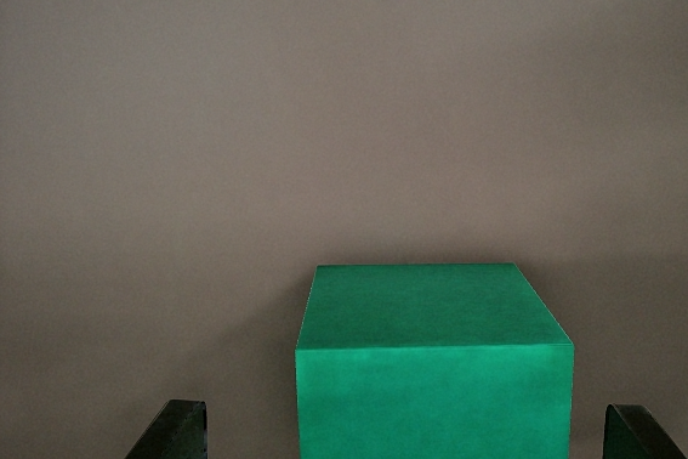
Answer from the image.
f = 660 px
1. Relative to my fingertips, how far to the side is pixel [666, 266]? I need it in cm. Reply in plain English.
Something like 6.4 centimeters to the right.
2. With depth held fixed, what translation aligns the gripper with pixel [311, 243]? I need it in cm. Reply in plain English.
Correction is 2.3 centimeters to the left and 3.6 centimeters up.
3. How far ahead of your fingertips is pixel [534, 245], counting only the way the gripper faces? I need it in cm. Reply in plain English.
Pixel [534, 245] is 2.4 centimeters ahead.
